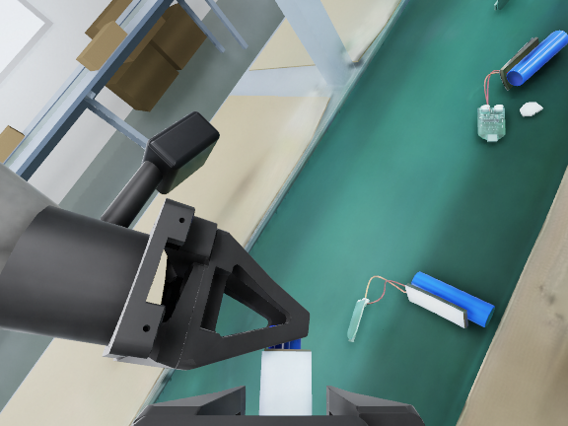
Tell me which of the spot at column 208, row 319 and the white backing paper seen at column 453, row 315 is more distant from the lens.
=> the white backing paper seen at column 453, row 315
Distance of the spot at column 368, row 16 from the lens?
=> around 23.3 in
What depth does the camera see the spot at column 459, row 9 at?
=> around 19.0 in
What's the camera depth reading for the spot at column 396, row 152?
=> around 16.4 in
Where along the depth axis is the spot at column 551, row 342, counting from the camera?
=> around 9.1 in
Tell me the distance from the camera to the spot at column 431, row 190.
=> around 14.3 in
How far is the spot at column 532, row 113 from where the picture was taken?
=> around 13.1 in
